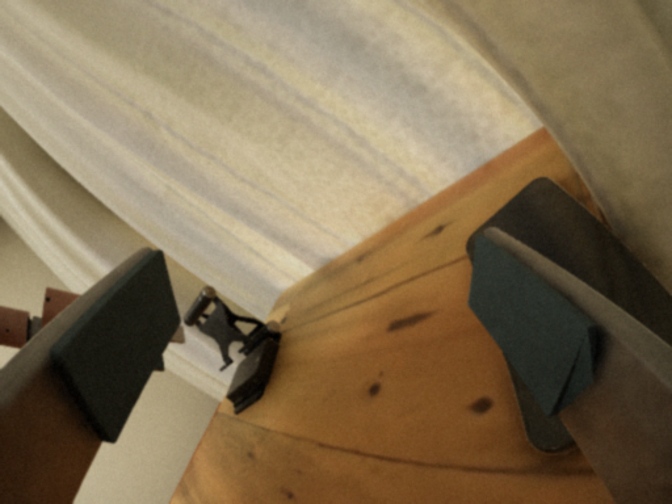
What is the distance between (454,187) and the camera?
323 mm

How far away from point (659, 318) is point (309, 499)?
23.3 cm

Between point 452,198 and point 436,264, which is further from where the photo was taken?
point 452,198

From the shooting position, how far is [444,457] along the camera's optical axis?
139mm

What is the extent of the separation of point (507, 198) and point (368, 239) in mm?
226

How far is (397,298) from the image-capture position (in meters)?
0.28

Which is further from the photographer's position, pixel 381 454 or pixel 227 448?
pixel 227 448

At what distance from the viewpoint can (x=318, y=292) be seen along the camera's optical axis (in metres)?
0.47

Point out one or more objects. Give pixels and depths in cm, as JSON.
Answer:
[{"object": "black folding phone stand", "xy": [247, 370], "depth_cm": 43.0}]

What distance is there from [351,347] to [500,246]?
24.1 centimetres

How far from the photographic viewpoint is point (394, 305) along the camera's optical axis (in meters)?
0.28

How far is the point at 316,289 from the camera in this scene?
0.48 metres

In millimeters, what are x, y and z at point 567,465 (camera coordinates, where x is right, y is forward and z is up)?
(89, 87, -82)

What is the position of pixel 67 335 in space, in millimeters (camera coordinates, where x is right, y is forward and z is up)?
(-43, 40, -13)

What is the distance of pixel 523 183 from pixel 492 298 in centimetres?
20.2

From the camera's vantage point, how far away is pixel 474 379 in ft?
0.52

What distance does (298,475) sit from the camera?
0.719 ft

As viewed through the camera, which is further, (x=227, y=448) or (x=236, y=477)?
(x=227, y=448)
